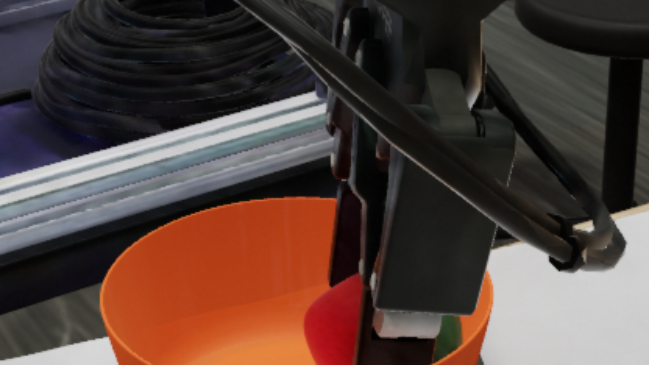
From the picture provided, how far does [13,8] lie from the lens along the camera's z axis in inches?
38.56

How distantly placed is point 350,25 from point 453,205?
8.0 centimetres

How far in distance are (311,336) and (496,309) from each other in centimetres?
9.8

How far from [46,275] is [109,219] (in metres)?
0.040

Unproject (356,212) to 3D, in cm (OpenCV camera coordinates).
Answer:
(1.0, 1.0, 51.2)

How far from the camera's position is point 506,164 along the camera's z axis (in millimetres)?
400

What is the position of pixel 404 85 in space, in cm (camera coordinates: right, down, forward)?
(2.1, -2.5, 42.0)

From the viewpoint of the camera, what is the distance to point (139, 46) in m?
0.807

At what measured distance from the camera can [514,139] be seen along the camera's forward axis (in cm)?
39.9

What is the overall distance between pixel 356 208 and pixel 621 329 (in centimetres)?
11.2

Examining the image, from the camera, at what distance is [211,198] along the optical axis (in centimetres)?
77.2

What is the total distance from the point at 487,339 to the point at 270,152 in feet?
0.858

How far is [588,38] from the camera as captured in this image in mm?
2197

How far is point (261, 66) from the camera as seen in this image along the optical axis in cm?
84.5

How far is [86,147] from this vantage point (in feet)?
2.703

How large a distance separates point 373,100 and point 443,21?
0.375 ft

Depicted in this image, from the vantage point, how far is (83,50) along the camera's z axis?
825mm

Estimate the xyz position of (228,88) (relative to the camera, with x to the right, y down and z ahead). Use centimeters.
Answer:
(-4.8, -4.8, 80.9)
